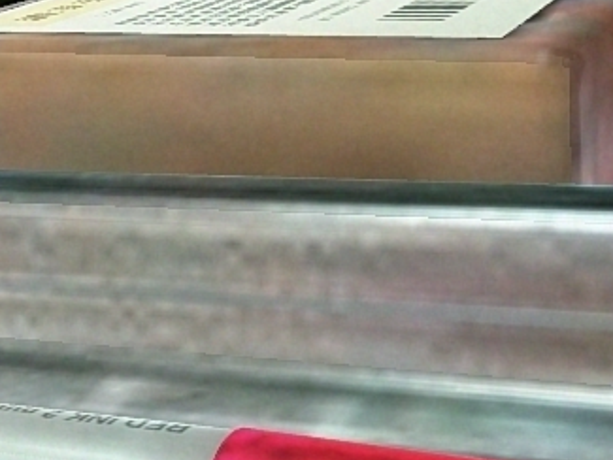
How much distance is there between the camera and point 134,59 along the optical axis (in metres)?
0.218

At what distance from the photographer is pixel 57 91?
0.227m

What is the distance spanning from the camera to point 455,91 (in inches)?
7.62

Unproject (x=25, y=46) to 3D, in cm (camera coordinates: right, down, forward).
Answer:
(-5.1, -3.3, 22.9)

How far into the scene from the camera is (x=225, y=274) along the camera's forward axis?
18.3 cm

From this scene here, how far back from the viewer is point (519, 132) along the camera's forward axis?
191 millimetres

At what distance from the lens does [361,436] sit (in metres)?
0.162

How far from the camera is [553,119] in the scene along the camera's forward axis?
18.9 centimetres

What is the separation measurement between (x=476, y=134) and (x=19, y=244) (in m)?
0.071

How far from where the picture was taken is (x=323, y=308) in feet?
0.583

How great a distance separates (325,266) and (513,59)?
0.043 metres

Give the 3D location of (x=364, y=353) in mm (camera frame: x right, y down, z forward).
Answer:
(8, 17, 176)

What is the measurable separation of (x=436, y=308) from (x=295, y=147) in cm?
4.7

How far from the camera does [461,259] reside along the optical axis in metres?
0.172

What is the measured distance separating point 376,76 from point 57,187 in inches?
2.05

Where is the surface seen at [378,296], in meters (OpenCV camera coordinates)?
(0.010, 0.009, 0.176)
